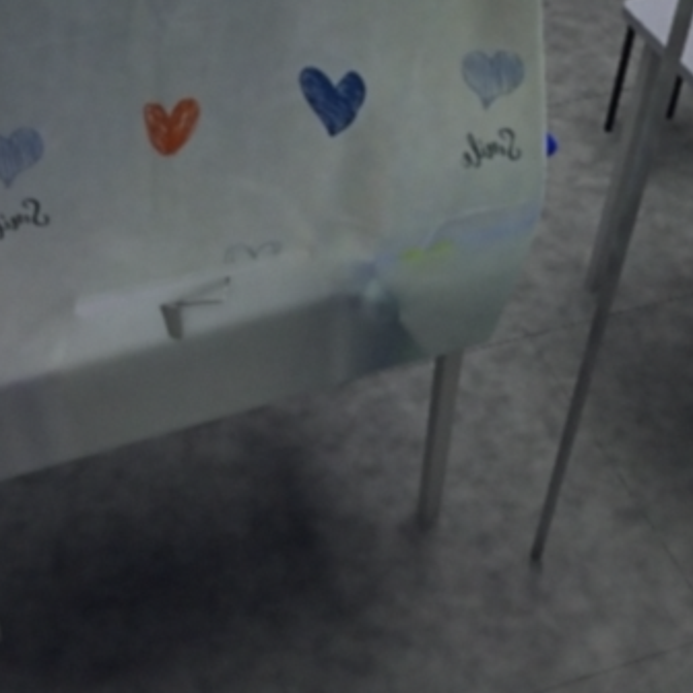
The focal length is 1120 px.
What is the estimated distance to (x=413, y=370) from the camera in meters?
2.53

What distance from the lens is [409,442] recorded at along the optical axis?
2.39m

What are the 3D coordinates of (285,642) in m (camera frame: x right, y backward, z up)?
(-0.113, -2.063, -0.548)

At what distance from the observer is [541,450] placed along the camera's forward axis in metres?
2.39

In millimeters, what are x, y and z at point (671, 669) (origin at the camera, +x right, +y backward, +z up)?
(584, -2053, -583)

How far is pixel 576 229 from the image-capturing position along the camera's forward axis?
287.0cm

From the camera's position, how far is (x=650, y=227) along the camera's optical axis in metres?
2.88

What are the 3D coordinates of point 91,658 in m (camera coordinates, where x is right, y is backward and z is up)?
(-0.468, -2.027, -0.574)

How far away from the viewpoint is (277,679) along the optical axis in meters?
2.01

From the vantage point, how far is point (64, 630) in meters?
2.06

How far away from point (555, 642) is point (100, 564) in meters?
0.88

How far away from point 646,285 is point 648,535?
723 mm

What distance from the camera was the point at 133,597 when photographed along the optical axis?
2.12 metres

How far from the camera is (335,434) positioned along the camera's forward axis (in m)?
2.40

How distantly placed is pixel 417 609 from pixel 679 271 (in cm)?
115.9

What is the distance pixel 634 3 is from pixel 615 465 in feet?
3.03

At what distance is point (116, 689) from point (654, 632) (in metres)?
0.99
